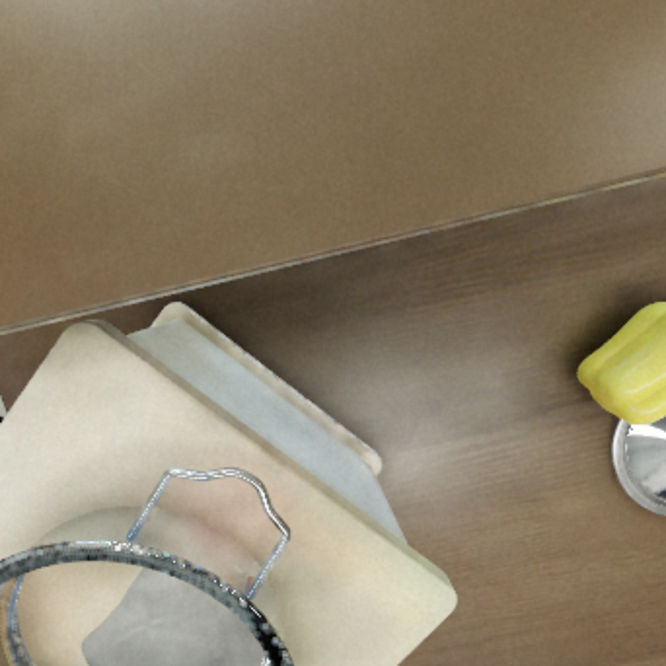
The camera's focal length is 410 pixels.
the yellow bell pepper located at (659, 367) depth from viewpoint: 21.4 cm
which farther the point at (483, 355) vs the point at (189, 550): The point at (483, 355)
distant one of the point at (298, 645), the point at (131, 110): The point at (298, 645)
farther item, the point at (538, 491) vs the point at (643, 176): The point at (538, 491)
